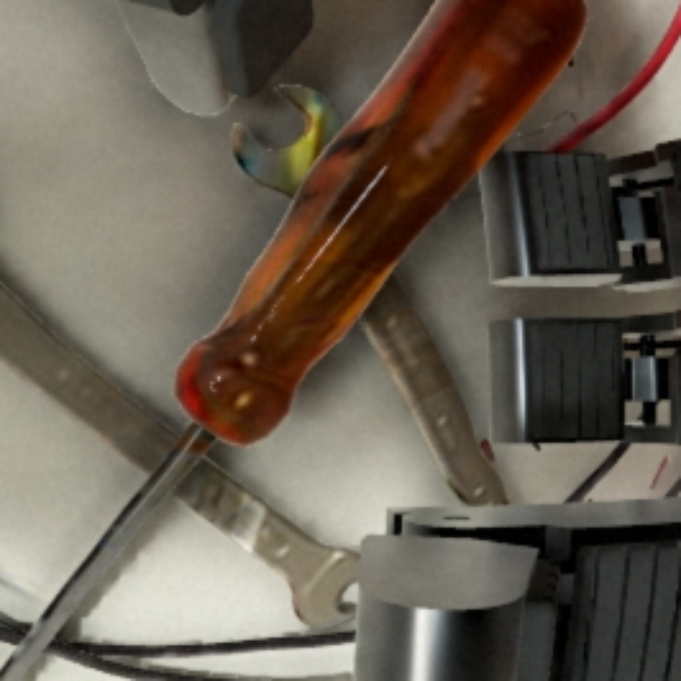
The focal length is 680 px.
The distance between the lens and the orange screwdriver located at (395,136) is 0.102 m.
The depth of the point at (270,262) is 0.109 m.
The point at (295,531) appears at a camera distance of 0.140 m.
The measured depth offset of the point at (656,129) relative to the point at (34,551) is 0.034 m.
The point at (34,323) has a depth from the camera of 0.104 m.
